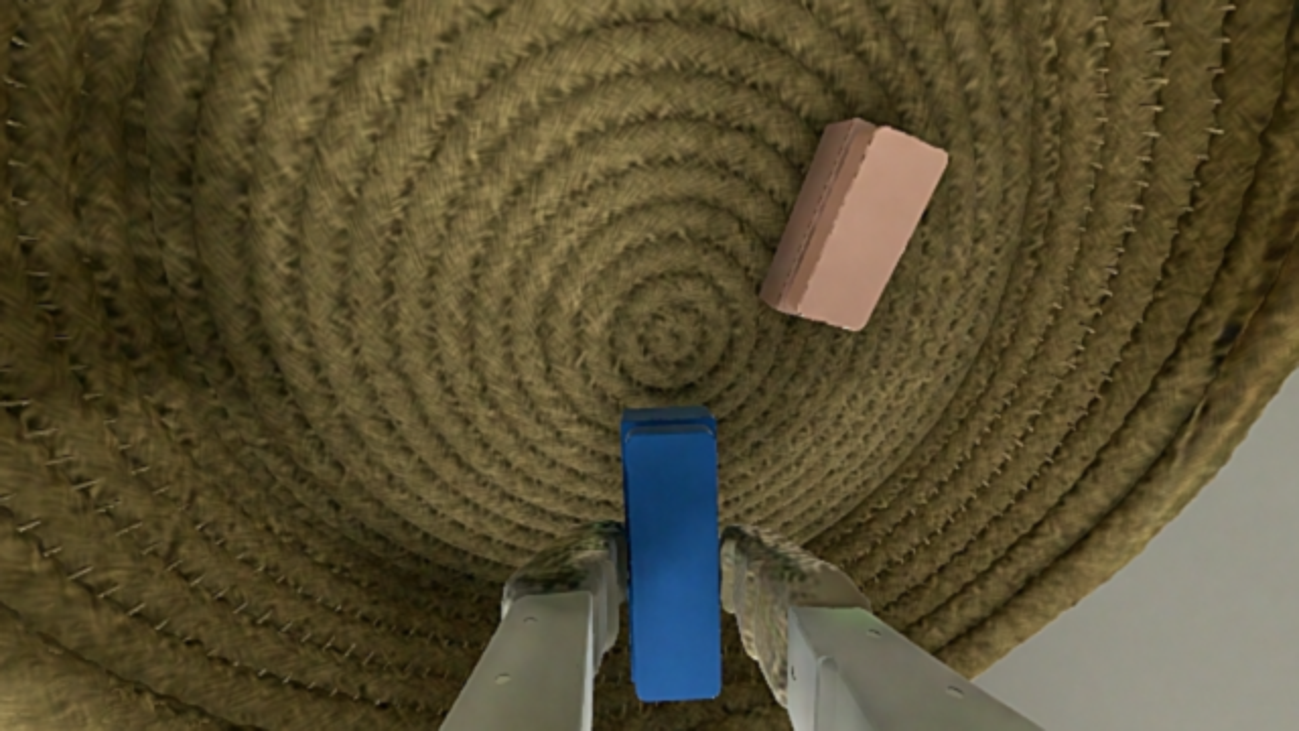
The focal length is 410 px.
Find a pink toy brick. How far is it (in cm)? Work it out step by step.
Pixel: (833, 271)
Edge pixels: (795, 203), (905, 246)
Size in the image = √((905 − 795)² + (246 − 203)²) = 118 px
Physical size ≈ 2.3 cm
Depth = focal length × physical size ÷ size in the image = 410 × 2.3 ÷ 118 = 8.0 cm
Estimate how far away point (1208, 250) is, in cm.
7.8
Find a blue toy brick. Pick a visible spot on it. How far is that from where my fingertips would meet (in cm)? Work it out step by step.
Where the fingertips would meet: pixel (641, 545), depth ≈ 9.0 cm
Blue toy brick: pixel (656, 593), depth ≈ 7.9 cm
Forward = object depth − fingertip depth = 7.9 − 9.0 = -1.1 cm
Right of the fingertips ≈ 0.3 cm
Down from the fingertips ≈ 0.4 cm
Straight-line distance = √(forward² + right² + down²) = √((-1.1)² + 0.3² + 0.4²) = 1.2 cm
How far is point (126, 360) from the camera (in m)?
0.068
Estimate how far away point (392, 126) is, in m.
0.070
